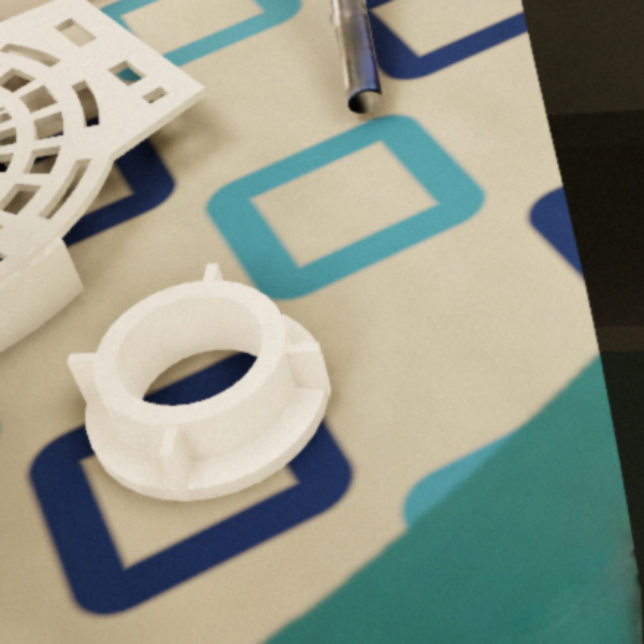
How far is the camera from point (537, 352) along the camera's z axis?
0.727 feet

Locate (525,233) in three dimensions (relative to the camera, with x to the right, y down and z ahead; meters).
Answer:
(0.039, -0.017, 0.244)

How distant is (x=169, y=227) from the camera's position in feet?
0.870

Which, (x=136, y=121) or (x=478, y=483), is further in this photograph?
(x=136, y=121)

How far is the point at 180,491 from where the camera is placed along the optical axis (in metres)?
0.209

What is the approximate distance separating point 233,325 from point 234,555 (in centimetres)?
4.6

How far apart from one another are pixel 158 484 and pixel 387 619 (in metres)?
0.047

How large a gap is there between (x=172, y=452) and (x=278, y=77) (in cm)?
12.4

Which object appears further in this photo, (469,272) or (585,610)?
(469,272)

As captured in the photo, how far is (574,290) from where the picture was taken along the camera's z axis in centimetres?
23.1

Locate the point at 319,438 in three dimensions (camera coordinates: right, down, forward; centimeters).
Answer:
(0.0, 2.0, 21.6)

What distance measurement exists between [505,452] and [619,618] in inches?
1.40

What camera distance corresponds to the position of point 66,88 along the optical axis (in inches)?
11.15

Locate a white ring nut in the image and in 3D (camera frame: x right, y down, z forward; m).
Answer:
[144,459], at (-0.030, 0.023, 0.214)

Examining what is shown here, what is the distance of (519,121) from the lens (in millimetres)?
269

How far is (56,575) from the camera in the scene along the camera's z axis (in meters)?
0.206

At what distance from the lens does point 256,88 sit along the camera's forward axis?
0.296 m

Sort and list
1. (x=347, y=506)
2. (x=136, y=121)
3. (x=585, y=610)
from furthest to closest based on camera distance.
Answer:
(x=136, y=121) → (x=347, y=506) → (x=585, y=610)
